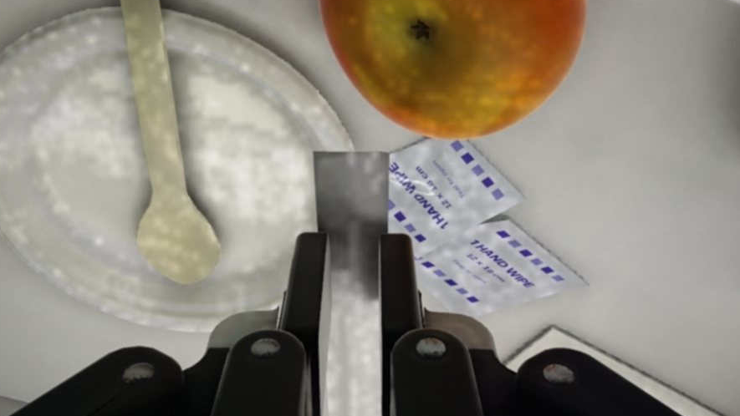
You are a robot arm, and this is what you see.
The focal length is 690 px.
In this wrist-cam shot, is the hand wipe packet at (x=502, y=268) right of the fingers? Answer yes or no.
Yes.
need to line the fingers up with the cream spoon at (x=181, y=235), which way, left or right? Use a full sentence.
From the hand's current position, the cream spoon at (x=181, y=235) is to the left.
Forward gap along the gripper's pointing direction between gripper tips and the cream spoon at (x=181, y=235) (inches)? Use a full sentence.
Moving straight along its axis, the tool tip reaches the level of the cream spoon at (x=181, y=235) after 5.0 inches.
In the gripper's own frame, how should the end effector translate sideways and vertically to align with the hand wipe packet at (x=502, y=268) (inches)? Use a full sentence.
Aligning the claw with the hand wipe packet at (x=502, y=268) in the tool frame takes 2.5 inches to the right and 2.9 inches down.
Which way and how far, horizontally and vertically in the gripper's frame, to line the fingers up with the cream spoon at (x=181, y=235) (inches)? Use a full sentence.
In the gripper frame, pointing the fingers straight at the cream spoon at (x=181, y=235) calls for a shift of 2.9 inches to the left and 2.3 inches down.
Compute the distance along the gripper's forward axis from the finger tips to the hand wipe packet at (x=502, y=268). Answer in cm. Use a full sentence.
Depth-wise, along the approach, the hand wipe packet at (x=502, y=268) lies in front of the fingers by 12.5 centimeters.
